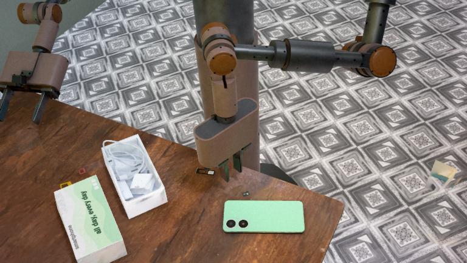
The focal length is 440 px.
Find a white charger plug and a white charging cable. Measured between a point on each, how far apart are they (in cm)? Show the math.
White charger plug: pixel (146, 182), depth: about 97.3 cm
White charging cable: pixel (110, 154), depth: about 102.6 cm
Gap across the image: about 11.2 cm
Depth gap = 102.6 - 97.3 = 5.3 cm
Total distance = sqrt(gap across the image^2 + depth gap^2) = sqrt(11.2^2 + 5.3^2) = 12.4 cm
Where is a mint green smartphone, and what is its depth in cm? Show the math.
Pixel: (246, 223)
Opposite edges: (223, 216), (303, 217)
Span in the image = sqrt((303 - 223)^2 + (217 - 216)^2) = 80 px
Actual span: about 16.8 cm
Distance from the camera = focal length * actual span / span in the image = 440 * 16.8 / 80 = 92.4 cm
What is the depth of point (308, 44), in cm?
80.1
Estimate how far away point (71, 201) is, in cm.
92.1
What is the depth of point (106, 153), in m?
1.04
